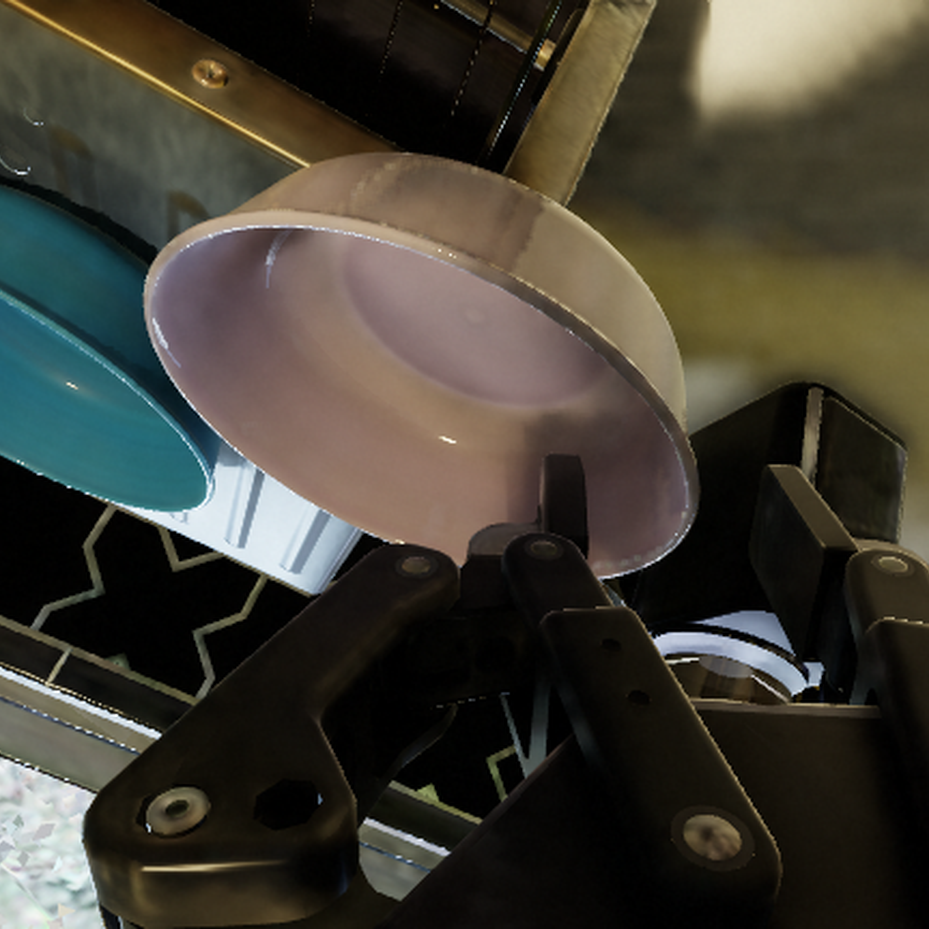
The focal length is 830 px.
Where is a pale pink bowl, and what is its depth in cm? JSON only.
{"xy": [355, 366], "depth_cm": 21.5}
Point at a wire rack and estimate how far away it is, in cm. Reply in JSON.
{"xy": [525, 65], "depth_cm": 24.0}
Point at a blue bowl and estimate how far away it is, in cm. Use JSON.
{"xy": [26, 332], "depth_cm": 26.6}
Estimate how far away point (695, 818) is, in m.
0.071
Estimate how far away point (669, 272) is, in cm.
51.2
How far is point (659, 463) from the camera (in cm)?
18.2
